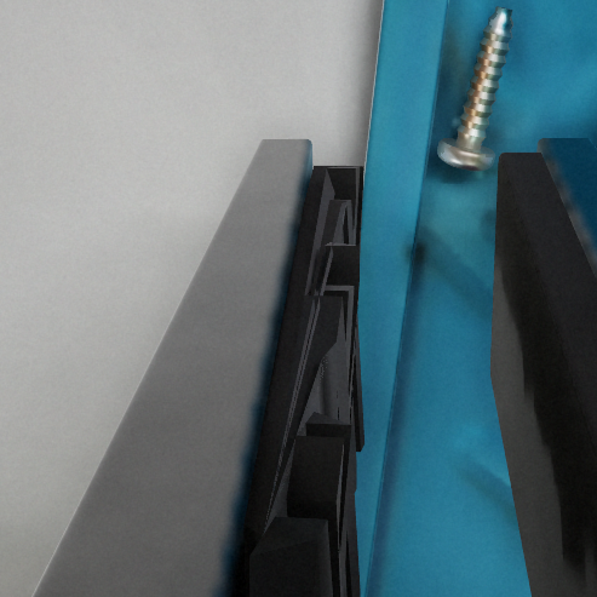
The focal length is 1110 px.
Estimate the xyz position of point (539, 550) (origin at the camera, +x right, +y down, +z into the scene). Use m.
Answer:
(0.013, 0.014, 0.062)

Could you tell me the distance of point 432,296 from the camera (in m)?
0.105

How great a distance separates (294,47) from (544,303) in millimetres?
48

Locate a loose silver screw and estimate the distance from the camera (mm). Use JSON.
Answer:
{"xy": [474, 122], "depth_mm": 94}

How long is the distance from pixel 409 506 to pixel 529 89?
45 millimetres

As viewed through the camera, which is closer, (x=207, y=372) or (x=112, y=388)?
(x=207, y=372)

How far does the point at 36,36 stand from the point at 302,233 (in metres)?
0.044

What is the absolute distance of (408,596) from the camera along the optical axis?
0.120 metres

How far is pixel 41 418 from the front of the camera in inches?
4.64

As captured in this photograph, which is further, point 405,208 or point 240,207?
point 405,208

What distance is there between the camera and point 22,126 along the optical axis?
0.104 m

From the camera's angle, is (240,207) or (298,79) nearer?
(240,207)

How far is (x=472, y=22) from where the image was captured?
93 mm

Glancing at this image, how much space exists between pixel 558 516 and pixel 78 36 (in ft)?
0.214

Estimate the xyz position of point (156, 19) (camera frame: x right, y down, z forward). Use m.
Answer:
(-0.013, -0.025, 0.099)

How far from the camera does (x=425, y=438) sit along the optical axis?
112 millimetres

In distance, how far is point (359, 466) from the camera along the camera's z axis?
0.366ft

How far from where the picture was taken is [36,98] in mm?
103
